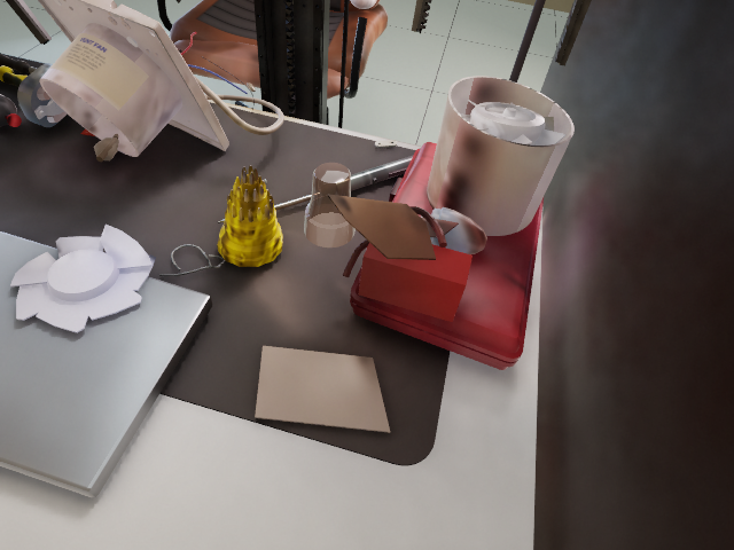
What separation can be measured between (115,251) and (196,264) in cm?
6.2

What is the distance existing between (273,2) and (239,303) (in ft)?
2.664

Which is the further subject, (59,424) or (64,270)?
(64,270)

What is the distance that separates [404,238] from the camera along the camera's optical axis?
0.343 metres

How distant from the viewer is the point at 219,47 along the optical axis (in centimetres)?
139.7

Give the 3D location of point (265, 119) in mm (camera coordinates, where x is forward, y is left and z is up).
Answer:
(575, 116, 177)

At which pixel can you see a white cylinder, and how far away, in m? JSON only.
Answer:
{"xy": [510, 156], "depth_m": 0.363}

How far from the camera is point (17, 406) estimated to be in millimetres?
314

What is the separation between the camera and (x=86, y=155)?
50.4cm

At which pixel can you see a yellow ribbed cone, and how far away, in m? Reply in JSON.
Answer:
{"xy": [246, 220], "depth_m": 0.396}

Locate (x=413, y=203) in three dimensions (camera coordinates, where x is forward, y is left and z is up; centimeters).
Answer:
(43.4, -4.0, 6.2)

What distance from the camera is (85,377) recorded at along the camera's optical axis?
12.96 inches

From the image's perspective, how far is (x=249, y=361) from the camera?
0.365 m

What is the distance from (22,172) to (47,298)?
19.2 centimetres

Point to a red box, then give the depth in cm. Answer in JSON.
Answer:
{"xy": [432, 268], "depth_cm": 32.9}

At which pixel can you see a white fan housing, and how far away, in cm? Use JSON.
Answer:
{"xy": [107, 81], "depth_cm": 42.3}

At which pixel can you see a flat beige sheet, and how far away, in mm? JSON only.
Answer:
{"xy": [338, 395], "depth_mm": 350}

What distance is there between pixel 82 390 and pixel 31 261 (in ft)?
0.396

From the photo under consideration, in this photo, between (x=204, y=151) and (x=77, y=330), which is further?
(x=204, y=151)

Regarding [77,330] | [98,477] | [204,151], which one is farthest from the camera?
[204,151]

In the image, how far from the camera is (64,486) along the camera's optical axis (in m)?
0.290

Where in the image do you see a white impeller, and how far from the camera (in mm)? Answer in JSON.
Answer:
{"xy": [60, 305], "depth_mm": 357}

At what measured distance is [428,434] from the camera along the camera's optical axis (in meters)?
0.340
